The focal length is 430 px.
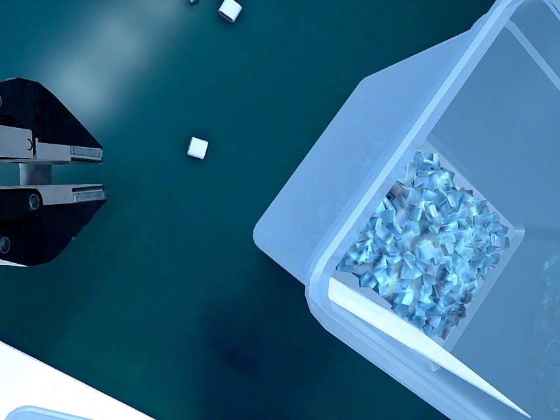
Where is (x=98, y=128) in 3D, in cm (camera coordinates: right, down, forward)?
(-10.1, -4.6, 23.7)

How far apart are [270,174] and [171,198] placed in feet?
0.207

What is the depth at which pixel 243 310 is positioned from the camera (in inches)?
10.85

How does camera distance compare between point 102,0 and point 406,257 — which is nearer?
point 102,0

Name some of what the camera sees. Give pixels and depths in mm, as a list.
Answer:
- light blue flakes (427, 220): 289 mm
- white paper (339, 291): 224 mm

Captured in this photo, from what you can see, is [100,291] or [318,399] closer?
[100,291]

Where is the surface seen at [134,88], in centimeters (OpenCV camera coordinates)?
(-8.2, -6.9, 24.2)

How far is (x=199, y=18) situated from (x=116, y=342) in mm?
196

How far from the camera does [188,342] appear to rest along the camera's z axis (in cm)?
26.5

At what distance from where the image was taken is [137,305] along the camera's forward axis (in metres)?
0.253

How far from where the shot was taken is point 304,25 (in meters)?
0.272

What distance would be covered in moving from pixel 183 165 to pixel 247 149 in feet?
0.134

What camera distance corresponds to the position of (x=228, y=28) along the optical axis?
256mm

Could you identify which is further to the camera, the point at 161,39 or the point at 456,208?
the point at 456,208

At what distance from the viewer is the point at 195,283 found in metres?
0.263

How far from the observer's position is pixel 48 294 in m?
0.236

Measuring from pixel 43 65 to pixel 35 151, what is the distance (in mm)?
132

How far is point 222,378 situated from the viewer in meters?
0.275
